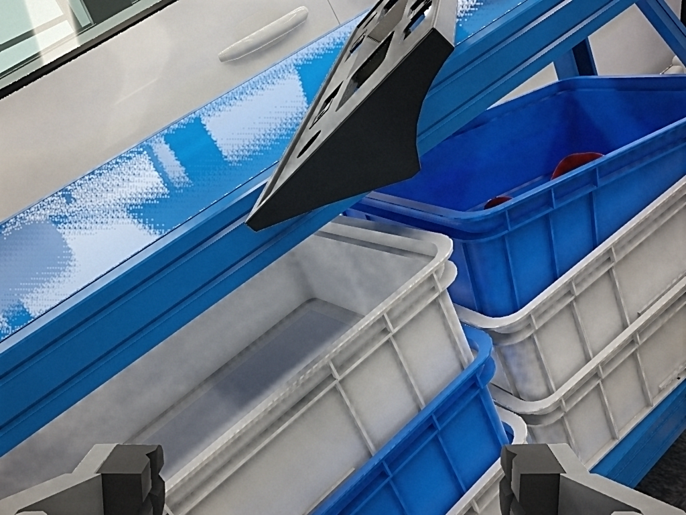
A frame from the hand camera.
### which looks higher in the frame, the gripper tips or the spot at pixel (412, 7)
the spot at pixel (412, 7)

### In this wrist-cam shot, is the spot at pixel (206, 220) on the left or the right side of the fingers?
left

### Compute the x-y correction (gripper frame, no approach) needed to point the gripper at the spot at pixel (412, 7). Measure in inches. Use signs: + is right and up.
2.2, 6.8

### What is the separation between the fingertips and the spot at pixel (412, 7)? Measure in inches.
17.3

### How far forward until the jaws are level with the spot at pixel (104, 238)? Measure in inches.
15.9

